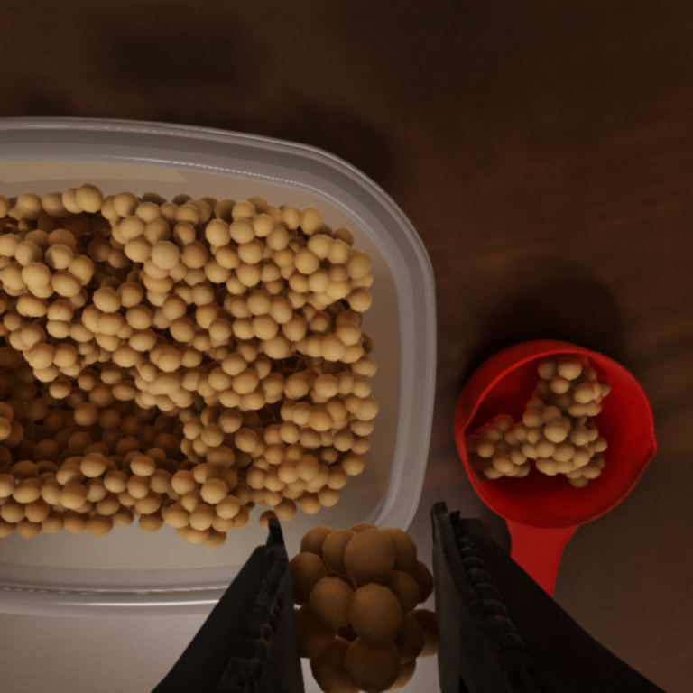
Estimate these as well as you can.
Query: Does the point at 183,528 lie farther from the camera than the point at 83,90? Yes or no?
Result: no
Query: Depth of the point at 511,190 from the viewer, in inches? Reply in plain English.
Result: From the look of it, the point at 511,190 is 8.0 in from the camera.
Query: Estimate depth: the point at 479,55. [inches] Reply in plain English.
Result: Looking through the camera, the point at 479,55 is about 7.6 in away.
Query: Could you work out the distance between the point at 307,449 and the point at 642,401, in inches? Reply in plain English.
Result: The distance from the point at 307,449 to the point at 642,401 is 4.5 in.
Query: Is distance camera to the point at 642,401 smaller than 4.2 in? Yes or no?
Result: no
